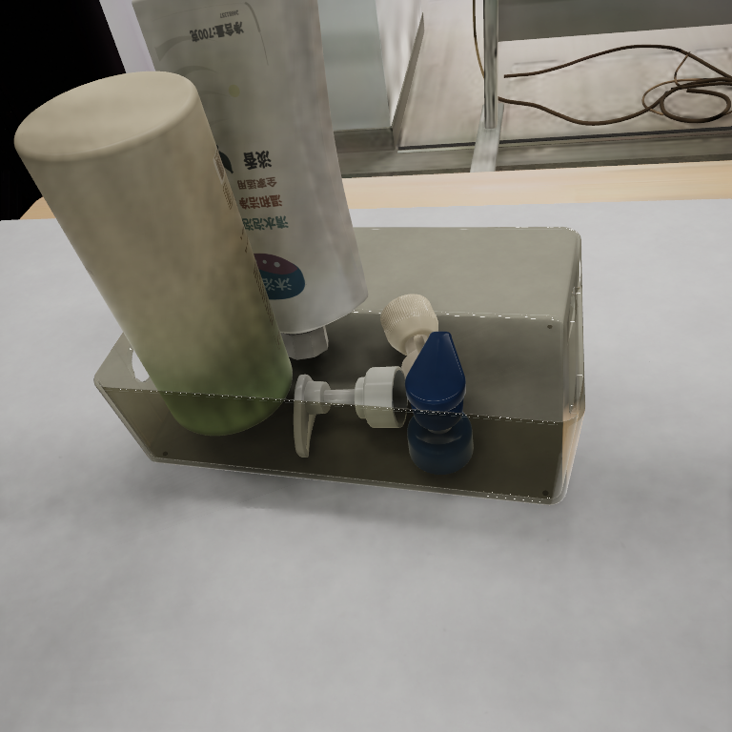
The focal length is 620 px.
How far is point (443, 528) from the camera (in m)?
0.332
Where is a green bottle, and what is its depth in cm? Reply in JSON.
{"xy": [157, 175], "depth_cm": 24.9}
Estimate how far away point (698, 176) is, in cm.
54.8
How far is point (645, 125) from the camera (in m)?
1.704
